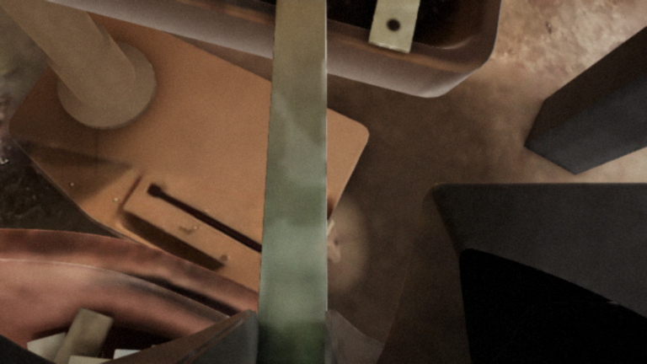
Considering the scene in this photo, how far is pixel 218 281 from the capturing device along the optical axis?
212 millimetres

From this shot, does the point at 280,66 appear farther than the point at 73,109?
No

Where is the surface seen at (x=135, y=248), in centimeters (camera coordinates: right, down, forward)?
(-8.7, 3.1, 21.6)

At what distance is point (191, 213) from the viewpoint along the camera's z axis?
922 millimetres

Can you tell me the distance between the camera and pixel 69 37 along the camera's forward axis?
717 mm

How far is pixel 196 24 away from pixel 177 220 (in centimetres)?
73.3

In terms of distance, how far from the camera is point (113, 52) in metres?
0.828

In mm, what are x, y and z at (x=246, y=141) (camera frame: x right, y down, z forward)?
(-160, -85, 968)

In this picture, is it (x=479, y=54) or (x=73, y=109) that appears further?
(x=73, y=109)

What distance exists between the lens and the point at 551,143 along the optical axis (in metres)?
1.044

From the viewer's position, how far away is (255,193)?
944 millimetres

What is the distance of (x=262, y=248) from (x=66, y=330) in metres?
0.187

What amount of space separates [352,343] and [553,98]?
116.2cm

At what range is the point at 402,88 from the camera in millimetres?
255

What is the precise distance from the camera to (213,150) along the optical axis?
0.957 meters

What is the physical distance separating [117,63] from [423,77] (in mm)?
766

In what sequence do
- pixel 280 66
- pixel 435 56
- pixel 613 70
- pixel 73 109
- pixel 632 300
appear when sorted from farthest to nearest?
pixel 73 109, pixel 613 70, pixel 435 56, pixel 280 66, pixel 632 300

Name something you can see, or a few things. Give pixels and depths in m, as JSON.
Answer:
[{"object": "metal strip", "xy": [388, 24], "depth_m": 0.217}]
